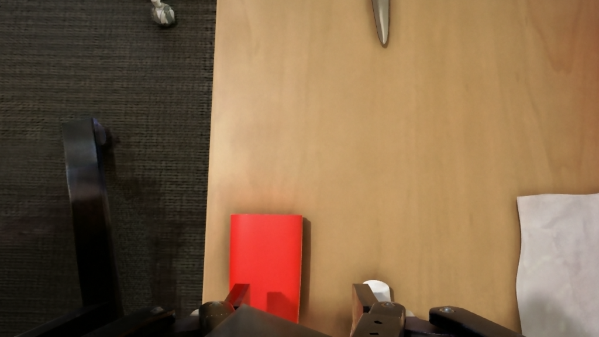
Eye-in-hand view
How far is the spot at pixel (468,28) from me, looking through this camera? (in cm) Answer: 25.2 cm.
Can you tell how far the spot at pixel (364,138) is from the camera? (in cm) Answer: 24.4 cm.
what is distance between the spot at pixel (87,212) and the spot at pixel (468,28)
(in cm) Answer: 93.4 cm.
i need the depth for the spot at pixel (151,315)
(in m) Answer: 0.125 m.
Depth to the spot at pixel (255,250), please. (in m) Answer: 0.215 m.
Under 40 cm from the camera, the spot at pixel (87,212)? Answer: Nope.
